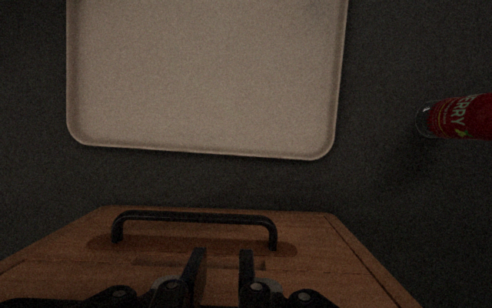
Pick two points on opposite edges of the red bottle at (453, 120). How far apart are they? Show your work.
Physical size ≈ 5.1 cm
Edge pixels: (453, 97), (453, 138)
Apparent size = 138 - 97 = 41 px
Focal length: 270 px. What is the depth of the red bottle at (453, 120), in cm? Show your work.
Depth = focal length * physical size / apparent size = 270 * 5.1 / 41 = 33.6 cm
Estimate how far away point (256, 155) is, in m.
0.39
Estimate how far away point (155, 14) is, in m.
0.38
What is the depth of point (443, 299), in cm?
42.2
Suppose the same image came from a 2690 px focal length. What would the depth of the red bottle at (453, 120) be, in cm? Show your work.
Depth = focal length * physical size / apparent size = 2690 * 5.1 / 41 = 334.6 cm
